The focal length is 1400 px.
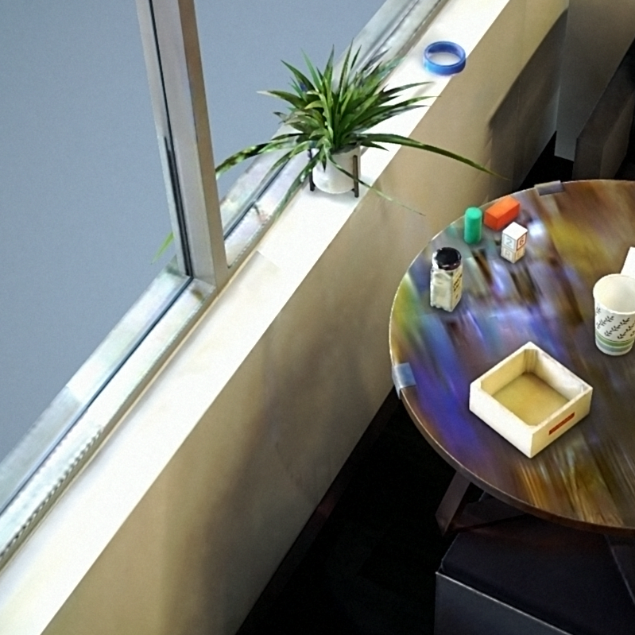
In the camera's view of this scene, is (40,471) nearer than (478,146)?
Yes

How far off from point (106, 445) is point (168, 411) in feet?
0.407

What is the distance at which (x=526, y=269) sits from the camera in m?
2.401

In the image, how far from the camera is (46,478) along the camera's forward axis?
2354mm

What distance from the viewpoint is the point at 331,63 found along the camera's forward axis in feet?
8.623

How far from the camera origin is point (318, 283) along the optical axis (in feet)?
9.128

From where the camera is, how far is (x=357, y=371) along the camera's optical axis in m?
3.182

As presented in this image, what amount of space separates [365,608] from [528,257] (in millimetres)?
1087

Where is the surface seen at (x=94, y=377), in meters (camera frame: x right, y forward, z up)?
(-0.394, 2.499, -0.107)

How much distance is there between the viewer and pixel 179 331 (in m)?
2.567

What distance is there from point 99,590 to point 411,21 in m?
1.520

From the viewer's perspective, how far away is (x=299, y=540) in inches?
125.62

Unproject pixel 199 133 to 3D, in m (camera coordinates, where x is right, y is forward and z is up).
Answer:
(-0.201, 2.381, 0.311)

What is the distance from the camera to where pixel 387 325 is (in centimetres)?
327.1

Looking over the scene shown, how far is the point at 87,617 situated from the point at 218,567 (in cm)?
50.2

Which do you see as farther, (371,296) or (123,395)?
(371,296)

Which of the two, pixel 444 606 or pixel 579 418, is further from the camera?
pixel 444 606
